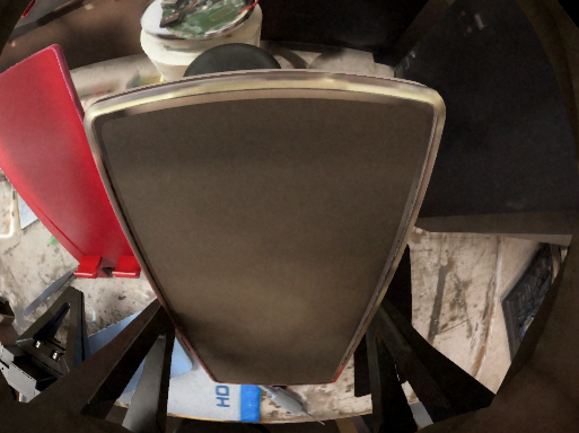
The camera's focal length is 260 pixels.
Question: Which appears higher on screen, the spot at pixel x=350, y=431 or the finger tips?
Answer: The finger tips.

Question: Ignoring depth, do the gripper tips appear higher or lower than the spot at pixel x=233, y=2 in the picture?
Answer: Lower.

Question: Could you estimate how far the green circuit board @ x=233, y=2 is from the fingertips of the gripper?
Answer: ~182 mm.

